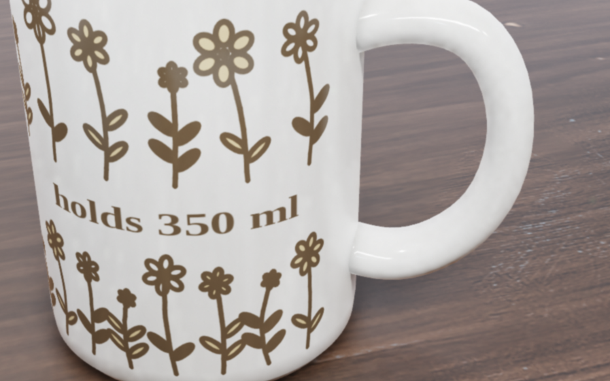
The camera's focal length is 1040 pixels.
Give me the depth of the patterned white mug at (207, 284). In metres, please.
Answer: 0.247
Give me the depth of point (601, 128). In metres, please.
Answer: 0.409
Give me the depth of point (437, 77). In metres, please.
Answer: 0.453
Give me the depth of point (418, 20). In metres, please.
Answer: 0.242
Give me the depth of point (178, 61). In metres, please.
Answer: 0.219
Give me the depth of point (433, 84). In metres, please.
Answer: 0.447
